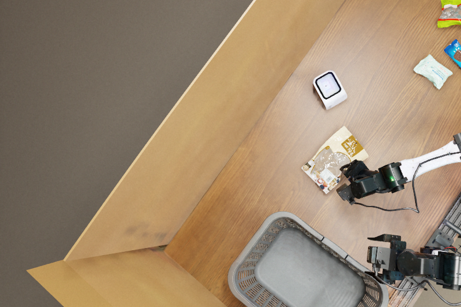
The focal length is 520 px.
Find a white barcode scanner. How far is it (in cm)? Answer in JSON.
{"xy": [322, 87], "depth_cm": 191.7}
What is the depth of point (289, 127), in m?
1.941
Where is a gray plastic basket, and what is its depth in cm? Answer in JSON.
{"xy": [306, 261], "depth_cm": 181.4}
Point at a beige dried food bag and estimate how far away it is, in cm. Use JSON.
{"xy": [334, 155], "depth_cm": 187.2}
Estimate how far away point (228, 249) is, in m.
1.874
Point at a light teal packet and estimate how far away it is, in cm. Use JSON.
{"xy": [424, 68], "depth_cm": 191.2}
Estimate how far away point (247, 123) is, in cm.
184.2
